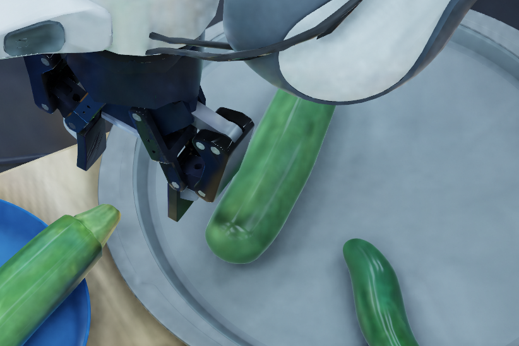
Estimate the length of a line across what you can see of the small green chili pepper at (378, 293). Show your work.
True span ~ 3.0 cm
Opposite edges: (354, 302), (400, 287)
Span in the image = sqrt((400 - 354)**2 + (302 - 287)**2) = 48 px
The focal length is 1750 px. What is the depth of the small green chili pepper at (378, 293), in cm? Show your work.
Distance = focal length * true span / span in the image = 1750 * 3.0 / 48 = 109.4 cm
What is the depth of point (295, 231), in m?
1.13
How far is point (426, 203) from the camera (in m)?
1.15
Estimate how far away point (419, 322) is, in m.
1.09
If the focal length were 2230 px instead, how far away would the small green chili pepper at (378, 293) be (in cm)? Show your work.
Distance = focal length * true span / span in the image = 2230 * 3.0 / 48 = 139.4 cm
